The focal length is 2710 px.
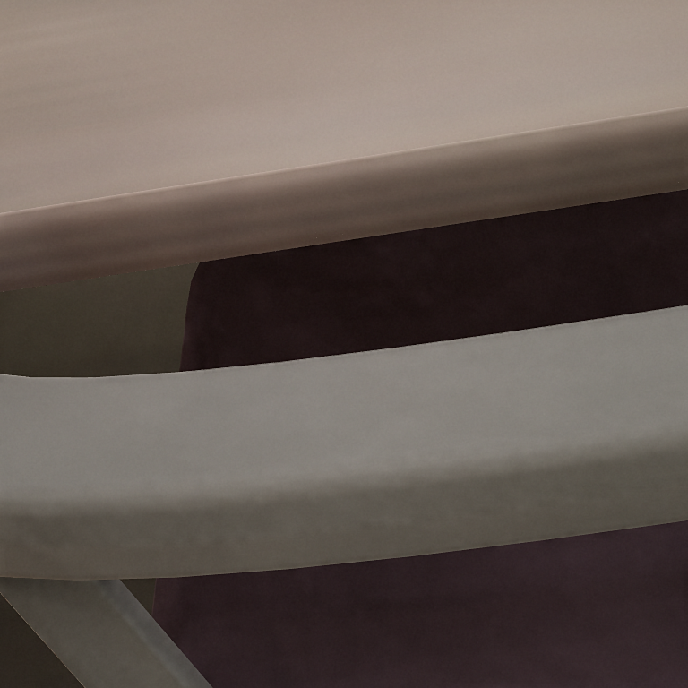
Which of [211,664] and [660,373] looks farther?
[211,664]

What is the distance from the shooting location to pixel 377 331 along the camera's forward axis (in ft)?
4.173

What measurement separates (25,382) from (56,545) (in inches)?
2.55

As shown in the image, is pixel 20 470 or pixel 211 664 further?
pixel 211 664

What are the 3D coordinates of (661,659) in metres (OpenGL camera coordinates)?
(0.128, -0.127, -1.089)

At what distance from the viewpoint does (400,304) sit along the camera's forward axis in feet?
4.206

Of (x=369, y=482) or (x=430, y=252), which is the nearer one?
(x=369, y=482)

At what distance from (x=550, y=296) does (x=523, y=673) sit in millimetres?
225

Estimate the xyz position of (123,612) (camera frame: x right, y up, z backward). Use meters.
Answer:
(-0.078, -0.095, -0.961)

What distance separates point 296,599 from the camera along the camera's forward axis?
1160mm

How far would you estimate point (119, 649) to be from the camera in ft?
3.183

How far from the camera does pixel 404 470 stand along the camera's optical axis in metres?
0.840

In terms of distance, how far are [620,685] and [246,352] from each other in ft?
0.937

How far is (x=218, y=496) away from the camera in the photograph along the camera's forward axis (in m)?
0.855

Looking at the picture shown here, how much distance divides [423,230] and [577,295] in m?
0.097

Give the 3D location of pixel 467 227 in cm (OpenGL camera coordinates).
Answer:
(6.0, 5.6, -131.1)

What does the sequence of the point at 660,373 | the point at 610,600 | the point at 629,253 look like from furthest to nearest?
the point at 629,253
the point at 610,600
the point at 660,373

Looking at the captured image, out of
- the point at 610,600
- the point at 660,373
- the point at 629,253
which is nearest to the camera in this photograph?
the point at 660,373

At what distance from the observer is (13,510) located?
881 millimetres

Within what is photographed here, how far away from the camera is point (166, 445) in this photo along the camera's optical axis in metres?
0.874

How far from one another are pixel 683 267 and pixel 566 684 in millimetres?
247

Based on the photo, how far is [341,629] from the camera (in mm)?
1142

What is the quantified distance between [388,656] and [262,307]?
0.783 ft
